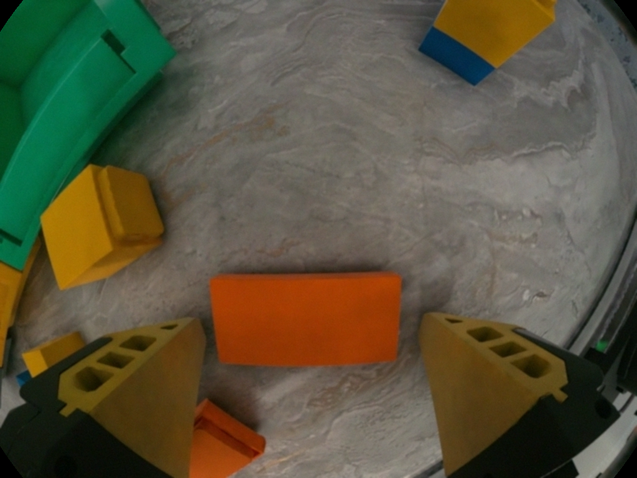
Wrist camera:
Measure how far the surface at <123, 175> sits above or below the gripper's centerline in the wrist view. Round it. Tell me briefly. 6 cm up relative to the gripper axis.
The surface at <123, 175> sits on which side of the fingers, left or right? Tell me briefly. I'm going with left.
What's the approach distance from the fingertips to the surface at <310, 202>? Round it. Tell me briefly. I'd say 2 cm.
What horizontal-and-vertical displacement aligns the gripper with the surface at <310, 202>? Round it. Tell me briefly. Shift 0 cm to the left and 4 cm up.
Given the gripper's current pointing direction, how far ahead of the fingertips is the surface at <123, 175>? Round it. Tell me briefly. 1 cm.
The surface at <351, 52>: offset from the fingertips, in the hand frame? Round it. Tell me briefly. 2 cm to the right, 10 cm up and 5 cm forward, gripper frame.
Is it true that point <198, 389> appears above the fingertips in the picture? No.
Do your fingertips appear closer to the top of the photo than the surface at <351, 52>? No.
